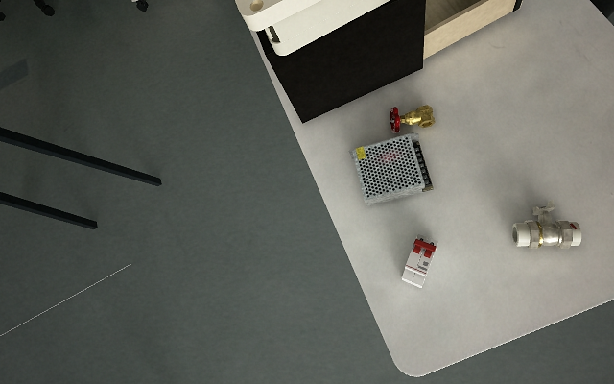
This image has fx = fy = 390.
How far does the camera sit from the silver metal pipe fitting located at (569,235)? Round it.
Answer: 2ft
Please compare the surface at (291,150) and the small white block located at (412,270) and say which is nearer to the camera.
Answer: The small white block located at (412,270)
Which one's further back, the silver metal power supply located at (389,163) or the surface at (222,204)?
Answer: The surface at (222,204)
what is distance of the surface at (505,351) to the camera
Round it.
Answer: 4ft
